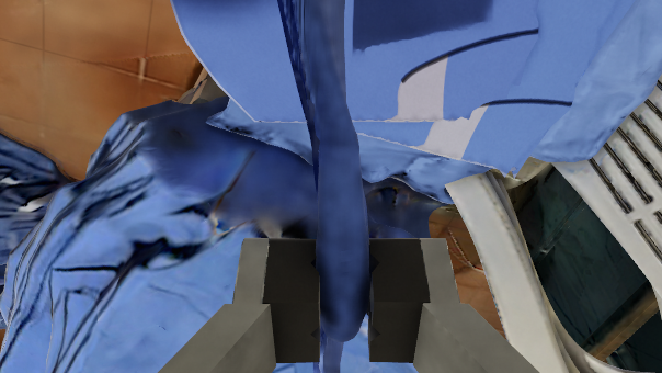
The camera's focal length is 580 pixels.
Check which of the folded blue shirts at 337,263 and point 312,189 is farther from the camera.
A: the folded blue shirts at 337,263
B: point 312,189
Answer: B
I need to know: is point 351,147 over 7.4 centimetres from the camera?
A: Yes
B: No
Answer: A
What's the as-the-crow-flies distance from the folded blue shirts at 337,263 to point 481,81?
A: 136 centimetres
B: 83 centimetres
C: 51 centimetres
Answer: C
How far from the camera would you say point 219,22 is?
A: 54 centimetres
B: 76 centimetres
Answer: A
